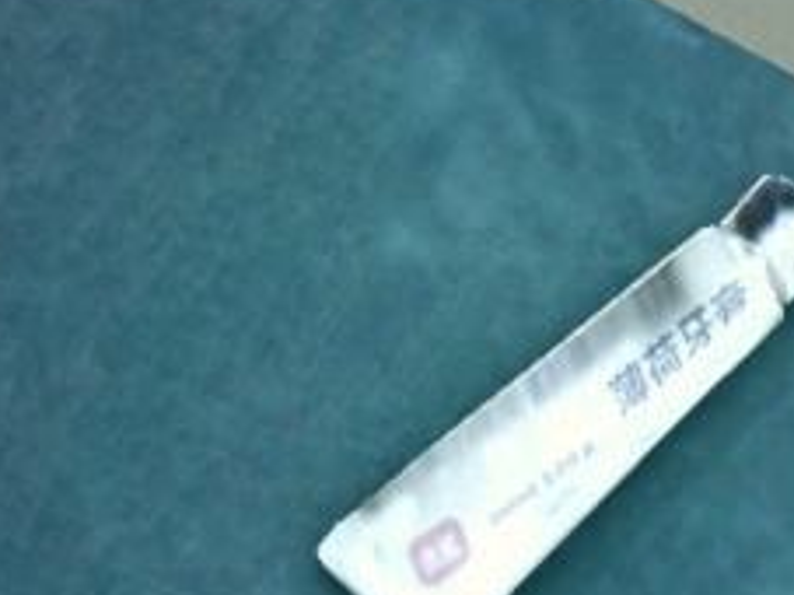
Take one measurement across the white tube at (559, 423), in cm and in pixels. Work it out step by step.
Real span: about 4.5 cm
Opposite edges: (514, 378), (618, 482)
Apparent span = sqrt((618 - 514)^2 + (482 - 378)^2) = 147 px
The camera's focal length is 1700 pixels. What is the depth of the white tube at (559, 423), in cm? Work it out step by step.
Distance = focal length * real span / apparent span = 1700 * 4.5 / 147 = 52.0 cm
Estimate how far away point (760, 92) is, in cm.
56.1
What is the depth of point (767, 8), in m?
1.407
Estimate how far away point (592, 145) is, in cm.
55.1
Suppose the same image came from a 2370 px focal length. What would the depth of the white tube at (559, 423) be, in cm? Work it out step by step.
Distance = focal length * real span / apparent span = 2370 * 4.5 / 147 = 72.6 cm
